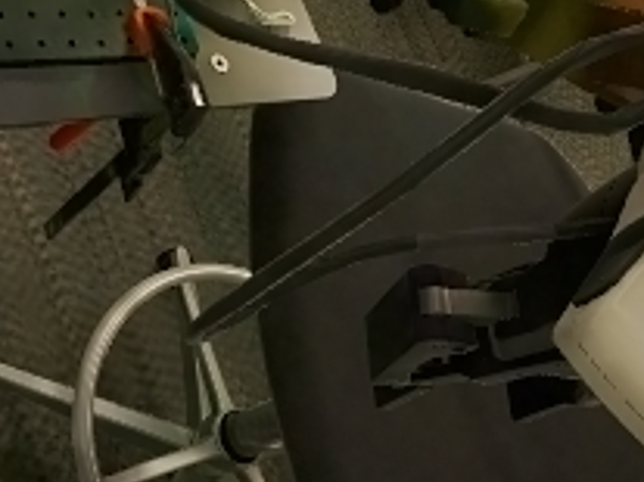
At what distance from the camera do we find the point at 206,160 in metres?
1.948

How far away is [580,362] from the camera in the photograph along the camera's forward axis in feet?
0.908

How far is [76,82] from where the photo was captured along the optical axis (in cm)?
76.9

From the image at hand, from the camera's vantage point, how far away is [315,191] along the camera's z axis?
0.981m

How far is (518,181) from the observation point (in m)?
1.167

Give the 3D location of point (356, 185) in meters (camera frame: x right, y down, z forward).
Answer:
(0.029, -0.053, 1.012)

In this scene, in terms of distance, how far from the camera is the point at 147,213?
5.964ft

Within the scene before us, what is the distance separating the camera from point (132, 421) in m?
1.472

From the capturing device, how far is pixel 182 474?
1472 mm

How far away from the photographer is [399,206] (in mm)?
1037
